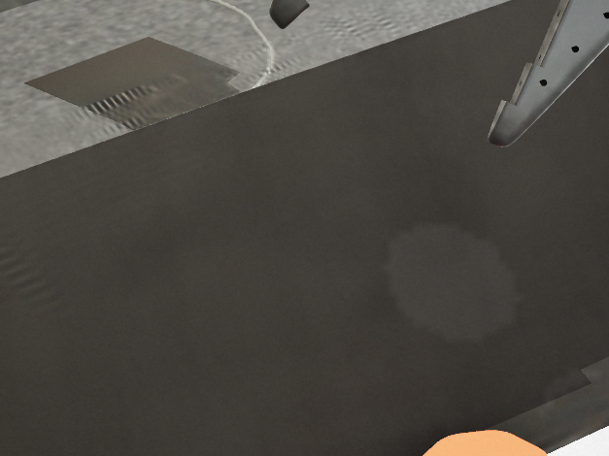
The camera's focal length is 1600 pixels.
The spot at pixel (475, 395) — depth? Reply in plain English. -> From where the picture was taken, the spot at pixel (475, 395) is about 383 millimetres away.
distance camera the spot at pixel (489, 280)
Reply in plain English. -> Measured from the camera, the spot at pixel (489, 280) is 417 millimetres away.
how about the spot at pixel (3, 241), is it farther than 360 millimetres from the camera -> Yes.
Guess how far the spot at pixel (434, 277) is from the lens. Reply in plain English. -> The estimated depth of the spot at pixel (434, 277) from the camera is 420 millimetres.
